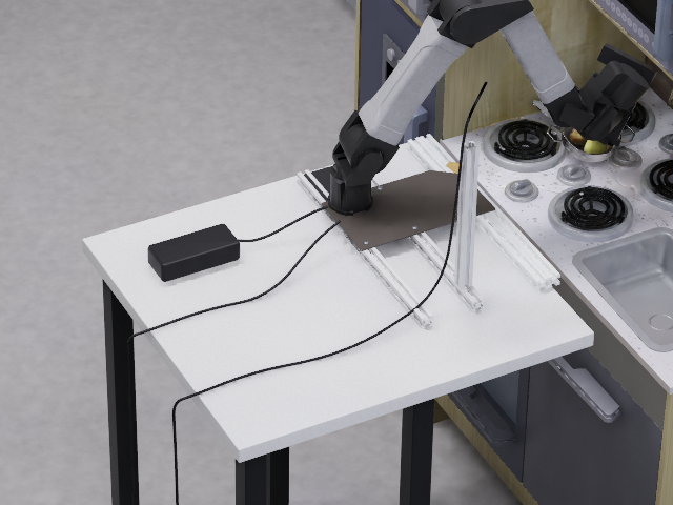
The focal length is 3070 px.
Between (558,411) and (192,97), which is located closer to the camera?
(558,411)

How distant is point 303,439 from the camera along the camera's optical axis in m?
4.31

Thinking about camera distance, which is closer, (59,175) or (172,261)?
(172,261)

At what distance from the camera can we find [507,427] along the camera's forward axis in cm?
502.3

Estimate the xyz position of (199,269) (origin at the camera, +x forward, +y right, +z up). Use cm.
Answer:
(457.5, -20.4, -2.6)

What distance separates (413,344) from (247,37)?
191.4cm

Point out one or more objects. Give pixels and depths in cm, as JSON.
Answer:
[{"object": "silver metal pot", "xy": [575, 152], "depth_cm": 488.0}]

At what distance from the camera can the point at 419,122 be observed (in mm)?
4965

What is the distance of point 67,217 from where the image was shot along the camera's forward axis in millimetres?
5768

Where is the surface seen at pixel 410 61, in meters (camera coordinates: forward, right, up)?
(4.546, 0.110, 0.282)

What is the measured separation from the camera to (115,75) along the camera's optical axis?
614.2cm

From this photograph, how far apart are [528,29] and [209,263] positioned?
0.59 m

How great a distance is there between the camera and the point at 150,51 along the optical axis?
20.382 feet

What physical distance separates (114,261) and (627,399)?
2.610 ft

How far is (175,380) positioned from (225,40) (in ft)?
3.52

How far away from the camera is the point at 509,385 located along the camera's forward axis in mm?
4999

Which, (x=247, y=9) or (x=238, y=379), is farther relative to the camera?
(x=247, y=9)

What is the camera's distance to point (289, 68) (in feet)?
20.24
